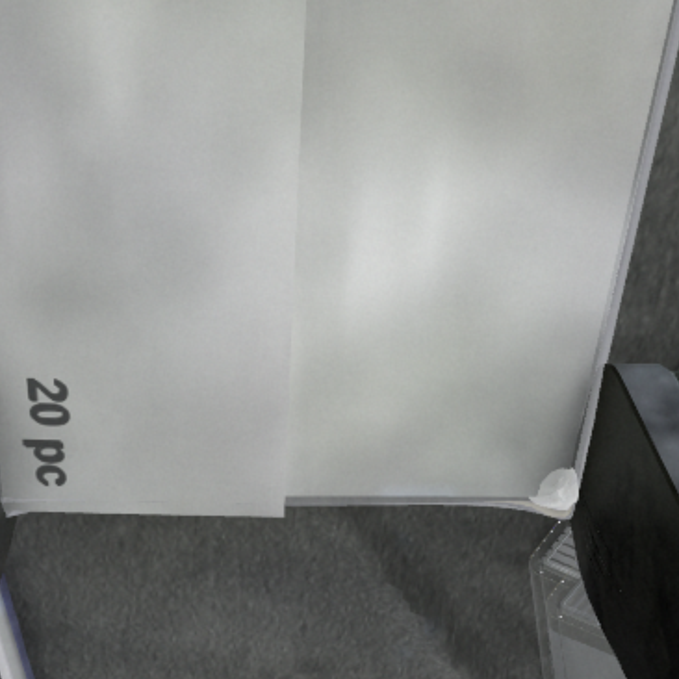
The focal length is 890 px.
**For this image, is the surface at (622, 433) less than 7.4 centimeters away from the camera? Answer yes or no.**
No.

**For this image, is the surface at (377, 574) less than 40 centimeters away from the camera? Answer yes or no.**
Yes.

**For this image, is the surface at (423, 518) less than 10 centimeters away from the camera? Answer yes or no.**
No.

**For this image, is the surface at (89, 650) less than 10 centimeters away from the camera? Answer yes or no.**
No.

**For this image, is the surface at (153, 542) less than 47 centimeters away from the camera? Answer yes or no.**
Yes.

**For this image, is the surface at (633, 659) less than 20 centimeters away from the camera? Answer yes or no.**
Yes.

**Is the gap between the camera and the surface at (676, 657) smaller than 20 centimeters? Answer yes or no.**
Yes.

